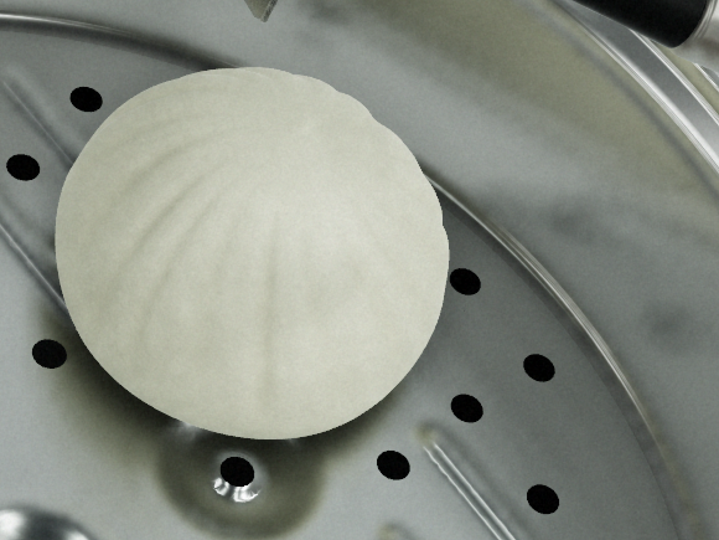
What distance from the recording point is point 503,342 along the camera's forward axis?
0.667 metres

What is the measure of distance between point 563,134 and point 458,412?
0.083 m

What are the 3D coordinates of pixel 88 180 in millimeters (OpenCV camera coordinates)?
(-53, -17, 625)

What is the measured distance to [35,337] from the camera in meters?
0.635

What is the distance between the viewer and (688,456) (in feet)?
2.146

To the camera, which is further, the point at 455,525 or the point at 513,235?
the point at 513,235

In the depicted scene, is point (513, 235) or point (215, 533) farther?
point (513, 235)

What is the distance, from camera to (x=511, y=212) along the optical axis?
0.679 m

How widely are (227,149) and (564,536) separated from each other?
4.16 inches

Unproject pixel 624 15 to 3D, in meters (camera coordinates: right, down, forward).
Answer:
(0.027, -0.026, 0.325)

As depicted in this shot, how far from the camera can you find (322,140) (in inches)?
24.07

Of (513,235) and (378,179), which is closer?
(378,179)

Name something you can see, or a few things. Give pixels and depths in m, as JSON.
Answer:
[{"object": "steamed baozi", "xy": [293, 220], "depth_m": 0.606}]

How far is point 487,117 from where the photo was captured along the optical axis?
2.191 feet

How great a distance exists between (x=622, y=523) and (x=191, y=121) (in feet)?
0.397

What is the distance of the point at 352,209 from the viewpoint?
2.006 feet

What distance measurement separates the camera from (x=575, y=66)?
643 millimetres
